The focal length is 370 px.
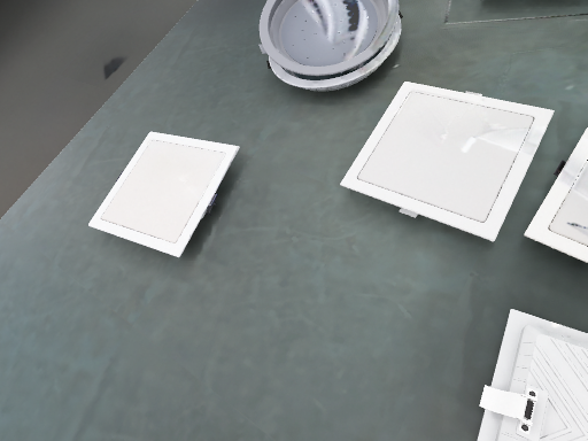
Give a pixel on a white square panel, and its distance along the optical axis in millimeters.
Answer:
(186, 176), 441 millimeters

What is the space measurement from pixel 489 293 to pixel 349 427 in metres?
0.161

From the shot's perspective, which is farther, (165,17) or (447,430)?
(165,17)

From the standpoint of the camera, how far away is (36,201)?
21.87 inches

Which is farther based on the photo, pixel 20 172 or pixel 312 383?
pixel 20 172

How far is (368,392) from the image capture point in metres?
0.309

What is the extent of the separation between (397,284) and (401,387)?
8.7cm

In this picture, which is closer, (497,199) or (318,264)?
(497,199)

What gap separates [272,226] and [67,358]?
26.7 cm

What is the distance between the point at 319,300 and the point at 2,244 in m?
0.473

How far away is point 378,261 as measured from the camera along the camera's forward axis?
36.0cm

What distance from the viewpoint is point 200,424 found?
0.336 meters

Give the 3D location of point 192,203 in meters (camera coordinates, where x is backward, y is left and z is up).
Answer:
(-0.418, 0.114, 0.019)

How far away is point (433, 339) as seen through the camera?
1.030 ft

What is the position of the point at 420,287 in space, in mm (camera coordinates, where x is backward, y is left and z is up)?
(-337, -114, -60)

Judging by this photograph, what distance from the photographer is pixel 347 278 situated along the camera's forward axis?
14.20 inches

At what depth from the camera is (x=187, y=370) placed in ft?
1.192

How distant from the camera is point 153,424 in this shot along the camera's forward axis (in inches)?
13.71

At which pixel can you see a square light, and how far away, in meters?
(160, 246), 0.403 meters
